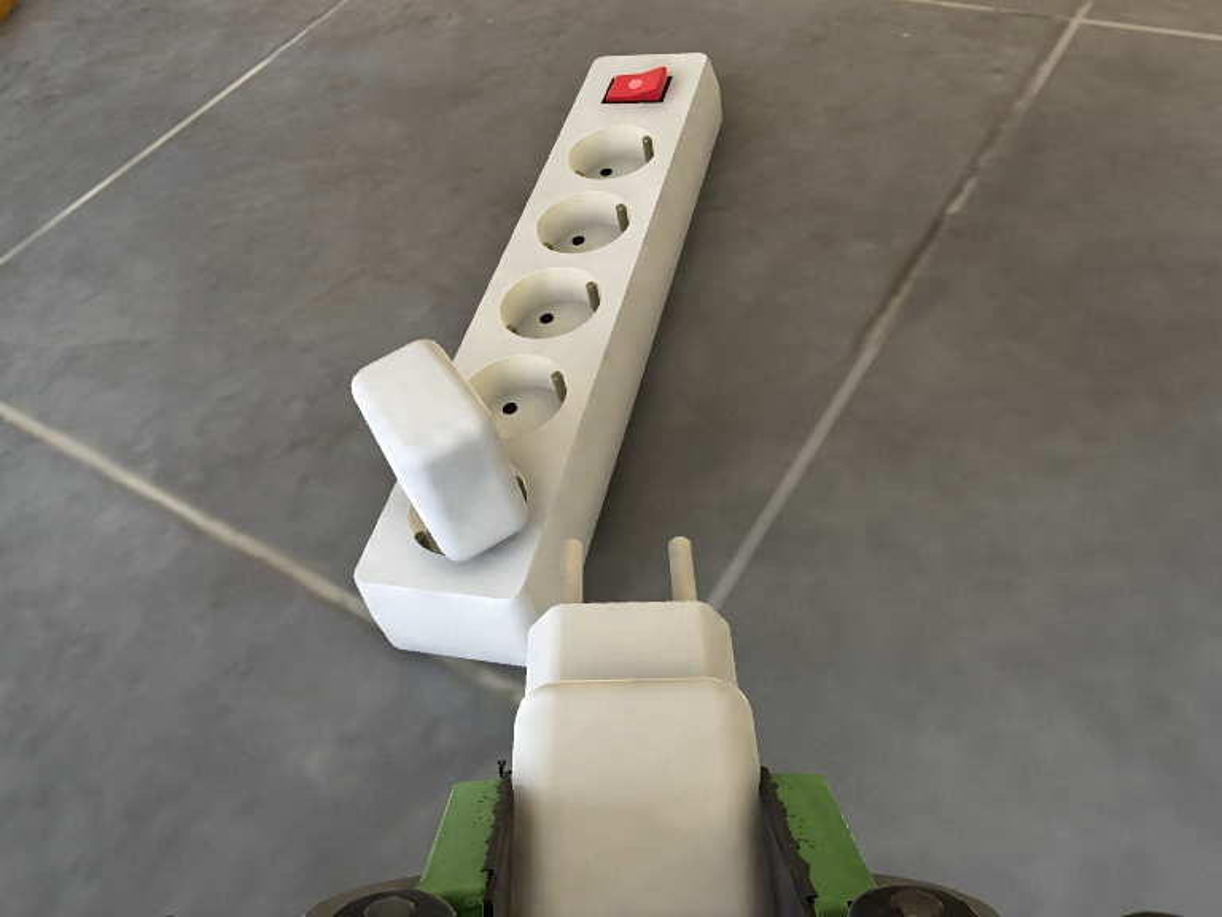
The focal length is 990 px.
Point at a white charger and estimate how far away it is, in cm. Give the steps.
Pixel: (474, 492)
Opposite edges: (393, 352), (496, 543)
Size in pixels = √((496 − 393)² + (543 − 352)²) = 217 px
Actual size ≈ 5.9 cm
Distance from the camera = focal length × actual size / size in pixels = 990 × 5.9 / 217 = 26.9 cm
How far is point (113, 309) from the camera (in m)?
0.44
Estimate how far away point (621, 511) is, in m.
0.33
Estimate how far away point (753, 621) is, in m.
0.29
